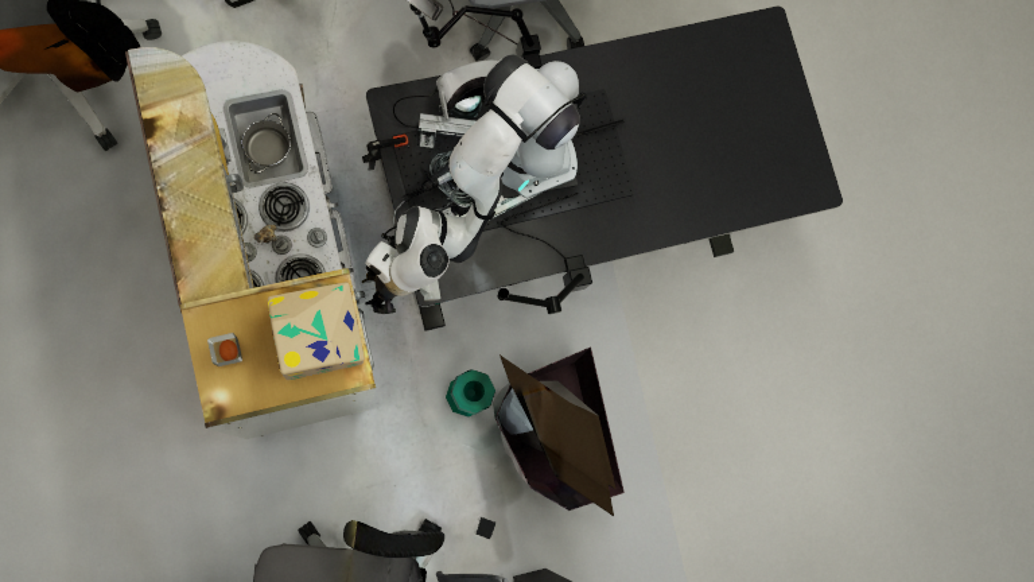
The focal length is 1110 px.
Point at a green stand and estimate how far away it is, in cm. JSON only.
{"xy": [474, 385], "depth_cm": 341.6}
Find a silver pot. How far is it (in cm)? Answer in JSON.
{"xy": [271, 142], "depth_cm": 308.6}
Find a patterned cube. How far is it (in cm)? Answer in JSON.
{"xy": [318, 325], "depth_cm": 235.3}
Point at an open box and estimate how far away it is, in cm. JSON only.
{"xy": [574, 433], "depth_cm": 304.5}
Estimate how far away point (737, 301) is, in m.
3.747
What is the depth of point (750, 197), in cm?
305.5
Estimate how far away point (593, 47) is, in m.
3.056
